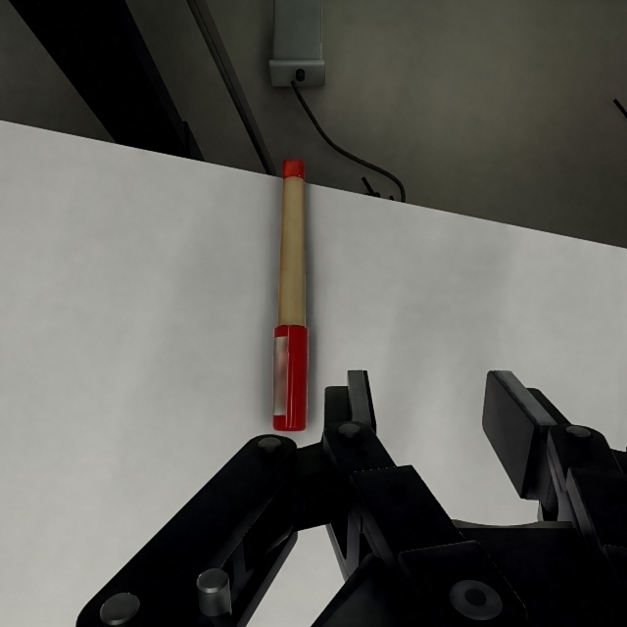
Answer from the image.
How far do you have to raise or lower the gripper, in its own frame, to point straight at point (x=336, y=230)?
1. 39 mm down
2. 39 mm up
Answer: 2. 39 mm up
Is the gripper pointing at point (x=450, y=249) tightly enough, meaning within 30 mm?
1. No
2. Yes
Answer: 1. No
How far left or right should I steer the arm to line up with point (x=490, y=504)?
1. 43 mm left
2. 43 mm right
Answer: 2. 43 mm right
With respect to the gripper, is point (x=336, y=230) located on the left or on the right?
1. right
2. left
Answer: 2. left
